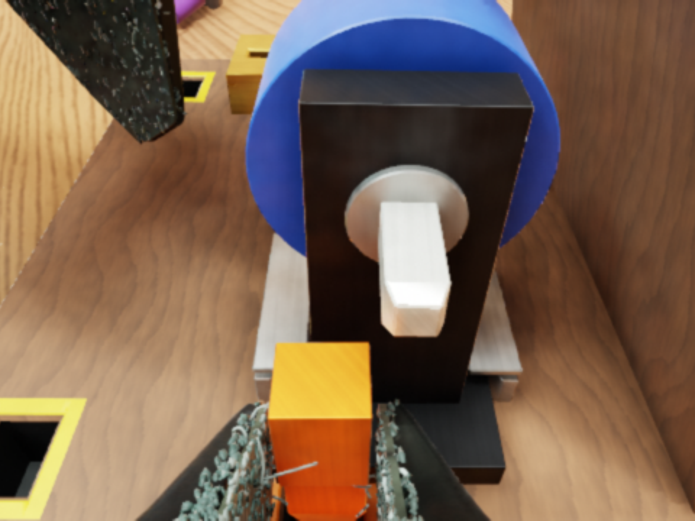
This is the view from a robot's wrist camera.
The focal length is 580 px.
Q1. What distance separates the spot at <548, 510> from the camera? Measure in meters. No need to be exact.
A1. 0.11 meters

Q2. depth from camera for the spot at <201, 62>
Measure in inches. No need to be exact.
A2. 10 inches

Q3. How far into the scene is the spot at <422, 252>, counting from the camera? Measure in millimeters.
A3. 73 millimeters

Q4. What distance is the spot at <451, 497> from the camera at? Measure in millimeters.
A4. 64 millimeters

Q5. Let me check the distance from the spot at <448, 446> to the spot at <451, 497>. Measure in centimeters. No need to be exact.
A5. 5 centimeters

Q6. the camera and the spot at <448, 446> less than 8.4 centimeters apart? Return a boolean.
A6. False

